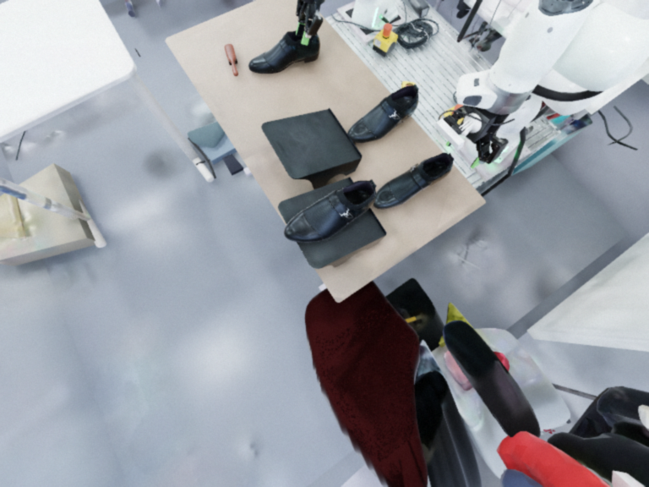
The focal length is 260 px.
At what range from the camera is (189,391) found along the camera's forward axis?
1478 millimetres

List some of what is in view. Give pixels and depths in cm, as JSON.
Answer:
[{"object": "emergency stop button", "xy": [387, 36], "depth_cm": 112.9}, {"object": "black shoe", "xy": [280, 53], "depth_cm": 92.4}, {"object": "black stand", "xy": [314, 146], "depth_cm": 79.1}]

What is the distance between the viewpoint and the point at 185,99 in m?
2.016

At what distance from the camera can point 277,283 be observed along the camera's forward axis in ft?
5.425

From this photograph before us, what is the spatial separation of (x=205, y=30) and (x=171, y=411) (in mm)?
1865

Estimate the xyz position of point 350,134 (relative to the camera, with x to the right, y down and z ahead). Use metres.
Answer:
(0.087, -0.370, 0.879)

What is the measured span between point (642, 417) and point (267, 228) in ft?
5.721

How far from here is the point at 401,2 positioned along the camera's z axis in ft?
4.207

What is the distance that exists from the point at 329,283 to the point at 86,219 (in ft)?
5.911

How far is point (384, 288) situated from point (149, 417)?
1.526 metres

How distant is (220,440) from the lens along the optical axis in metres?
1.419

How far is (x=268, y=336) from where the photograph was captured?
5.145 feet

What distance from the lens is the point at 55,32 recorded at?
1.029m

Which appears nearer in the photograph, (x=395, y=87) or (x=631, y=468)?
(x=631, y=468)

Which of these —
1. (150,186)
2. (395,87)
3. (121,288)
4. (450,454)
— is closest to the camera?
(450,454)

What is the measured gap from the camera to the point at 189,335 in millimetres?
1559

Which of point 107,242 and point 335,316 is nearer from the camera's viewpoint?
point 335,316

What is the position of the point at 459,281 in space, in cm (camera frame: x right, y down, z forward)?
(87.4, 24.4, 168.7)
